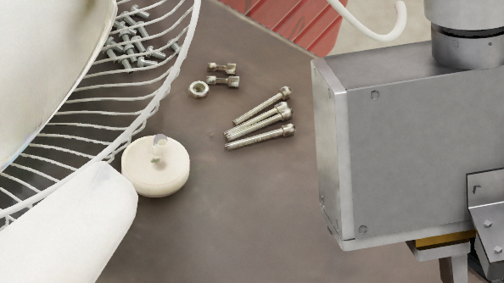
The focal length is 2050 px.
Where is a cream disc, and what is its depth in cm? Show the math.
Position in the image: (169, 173)
Endpoints: (121, 165), (189, 165)
Span in the image = 189 − 121 = 68 px
True span ≈ 4.1 cm
Depth = focal length × true span / span in the image = 2050 × 4.1 / 68 = 123.6 cm
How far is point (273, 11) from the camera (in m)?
2.051
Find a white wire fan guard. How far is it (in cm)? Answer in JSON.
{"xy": [138, 121], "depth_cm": 114.9}
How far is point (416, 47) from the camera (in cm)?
97.4
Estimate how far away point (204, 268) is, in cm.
120.2
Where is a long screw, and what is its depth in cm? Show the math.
Position in the image: (264, 136)
Endpoints: (225, 147), (295, 127)
Span in the image = √((295 − 225)² + (147 − 127)²) = 73 px
True span ≈ 4.6 cm
Depth = focal length × true span / span in the image = 2050 × 4.6 / 73 = 129.2 cm
